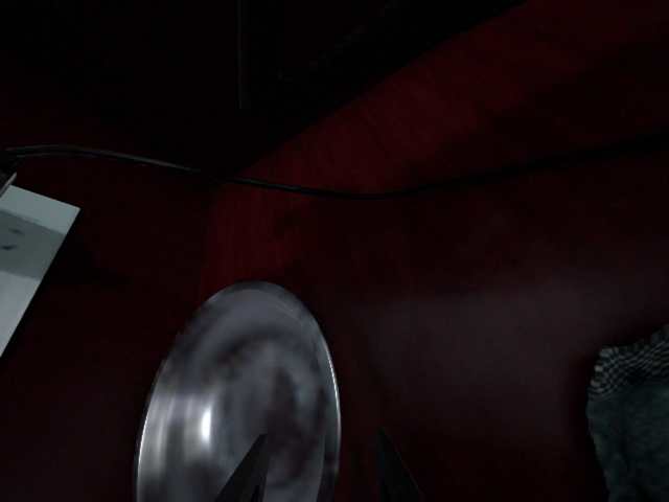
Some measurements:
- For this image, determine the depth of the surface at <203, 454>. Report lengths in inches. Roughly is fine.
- 8 inches
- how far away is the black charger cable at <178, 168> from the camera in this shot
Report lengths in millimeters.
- 139 millimeters
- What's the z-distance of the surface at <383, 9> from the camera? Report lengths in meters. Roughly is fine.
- 0.06 meters
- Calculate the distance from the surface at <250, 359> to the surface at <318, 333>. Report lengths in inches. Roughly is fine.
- 4 inches
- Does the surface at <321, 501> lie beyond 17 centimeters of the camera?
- Nope
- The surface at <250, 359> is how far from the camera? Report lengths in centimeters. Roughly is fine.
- 22 centimeters
